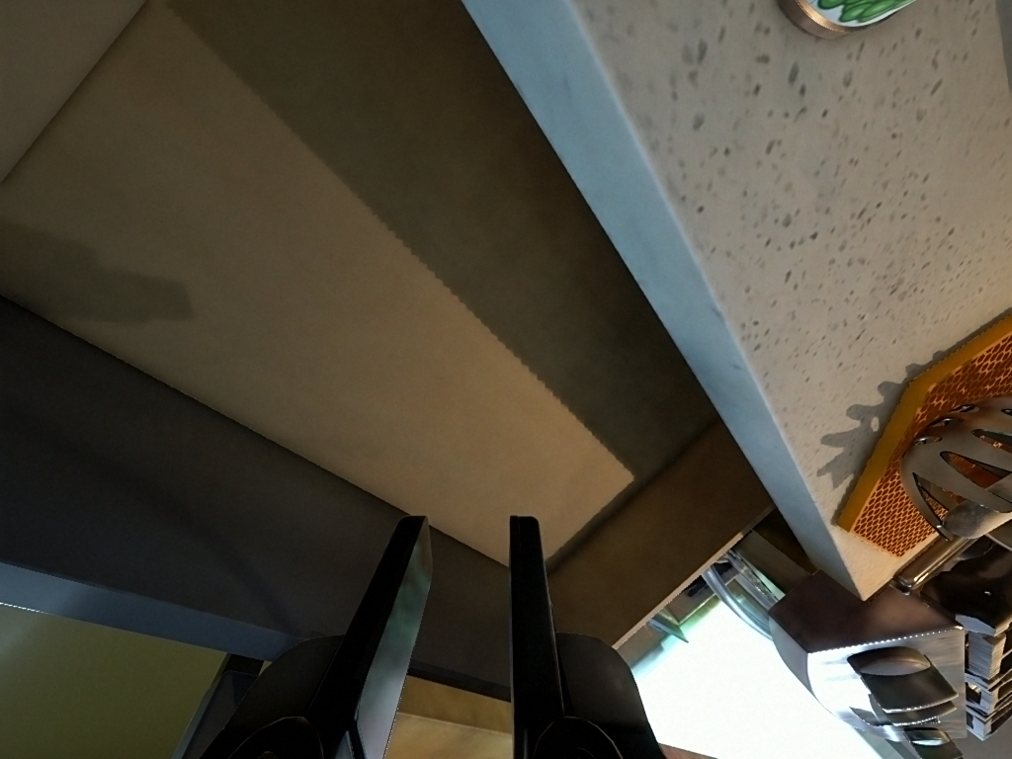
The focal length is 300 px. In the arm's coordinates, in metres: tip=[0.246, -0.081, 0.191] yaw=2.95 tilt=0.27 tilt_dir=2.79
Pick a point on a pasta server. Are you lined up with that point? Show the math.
Pasta server: pixel (929, 476)
Where the gripper would land: (435, 347)
Gap right in the picture: about 0.220 m
Gap up in the picture: about -0.024 m
Picture right, in the arm's axes = (cos(yaw), sin(yaw)) = (cos(2.95), sin(2.95)) = (-0.982, 0.190)
Picture up, in the arm's axes = (-sin(yaw), cos(yaw)) = (-0.190, -0.982)
Move = gap right * picture right + gap up * picture up = 0.220 * (-0.982, 0.190) + (-0.024) * (-0.190, -0.982) = (-0.211, 0.065) m
New position = tip + move = (0.246, -0.081) + (-0.211, 0.065) = (0.035, -0.016) m
Distance to move = sqrt((-0.211)^2 + 0.065^2) = 0.221 m
Lined up (within 0.02 m)? 0.221 >= 0.02, so no
